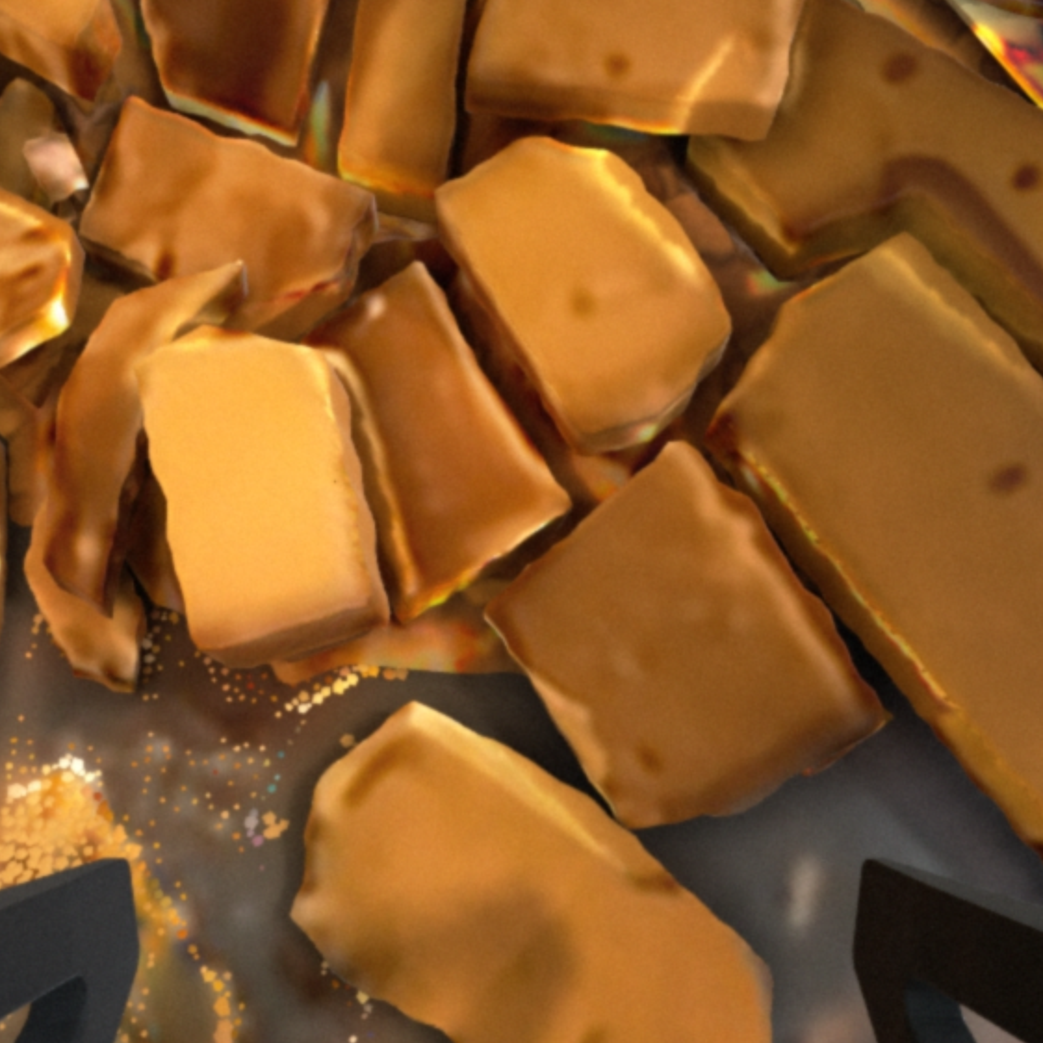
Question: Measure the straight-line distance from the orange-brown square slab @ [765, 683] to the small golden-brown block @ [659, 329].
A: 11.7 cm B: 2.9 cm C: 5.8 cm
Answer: C: 5.8 cm

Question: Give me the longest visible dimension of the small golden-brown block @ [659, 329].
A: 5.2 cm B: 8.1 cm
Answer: A: 5.2 cm

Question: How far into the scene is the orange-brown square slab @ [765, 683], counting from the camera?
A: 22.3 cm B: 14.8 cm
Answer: B: 14.8 cm

